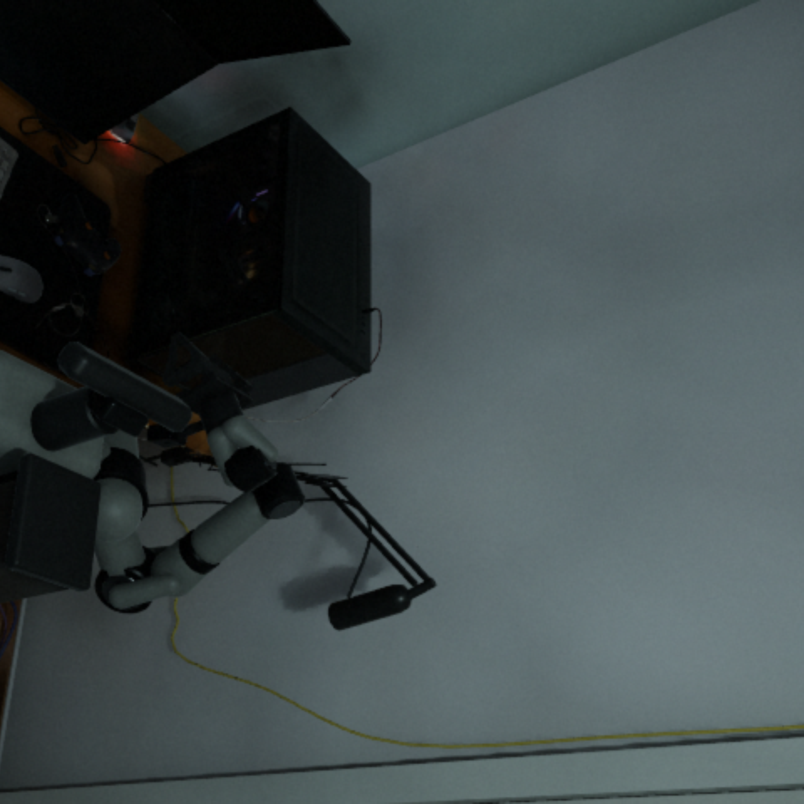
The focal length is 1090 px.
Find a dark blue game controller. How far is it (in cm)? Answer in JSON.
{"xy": [77, 240], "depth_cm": 196.6}
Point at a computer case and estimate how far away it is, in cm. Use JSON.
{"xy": [278, 350], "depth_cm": 199.4}
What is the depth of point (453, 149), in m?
2.369
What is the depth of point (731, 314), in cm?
182.9
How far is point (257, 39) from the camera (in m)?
1.800
